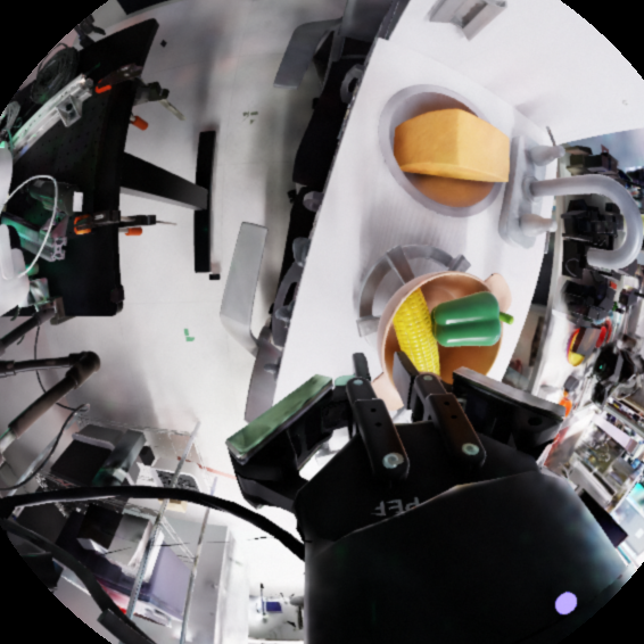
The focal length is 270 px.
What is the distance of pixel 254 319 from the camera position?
118.2 centimetres

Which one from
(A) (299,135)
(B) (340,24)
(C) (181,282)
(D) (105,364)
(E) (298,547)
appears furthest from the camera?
(D) (105,364)

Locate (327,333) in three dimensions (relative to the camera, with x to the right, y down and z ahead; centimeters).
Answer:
(0.5, 1.2, 27.8)

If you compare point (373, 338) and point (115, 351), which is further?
point (115, 351)

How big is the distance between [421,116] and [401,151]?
4.9 centimetres

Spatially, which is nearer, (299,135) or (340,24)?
(340,24)

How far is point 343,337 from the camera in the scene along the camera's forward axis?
0.919 ft

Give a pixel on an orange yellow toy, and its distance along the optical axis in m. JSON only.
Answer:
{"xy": [427, 142], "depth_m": 0.204}

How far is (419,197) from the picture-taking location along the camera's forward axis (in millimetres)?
244

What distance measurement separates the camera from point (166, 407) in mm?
1285

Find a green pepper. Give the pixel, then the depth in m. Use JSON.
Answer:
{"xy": [481, 319], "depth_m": 0.184}

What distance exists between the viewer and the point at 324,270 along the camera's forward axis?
0.852ft

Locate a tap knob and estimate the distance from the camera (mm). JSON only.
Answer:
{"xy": [544, 158], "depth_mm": 200}

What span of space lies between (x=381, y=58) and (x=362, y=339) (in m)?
0.328

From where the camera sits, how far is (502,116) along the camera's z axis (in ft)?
0.717

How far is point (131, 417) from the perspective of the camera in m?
1.290

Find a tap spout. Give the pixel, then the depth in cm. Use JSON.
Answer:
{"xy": [576, 183], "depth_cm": 15.7}

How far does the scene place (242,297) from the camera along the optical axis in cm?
49.7

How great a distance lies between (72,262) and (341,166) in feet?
1.590

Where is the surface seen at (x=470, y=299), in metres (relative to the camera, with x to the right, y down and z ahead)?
(0.115, -0.017, 0.188)

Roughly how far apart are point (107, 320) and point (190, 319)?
521 millimetres
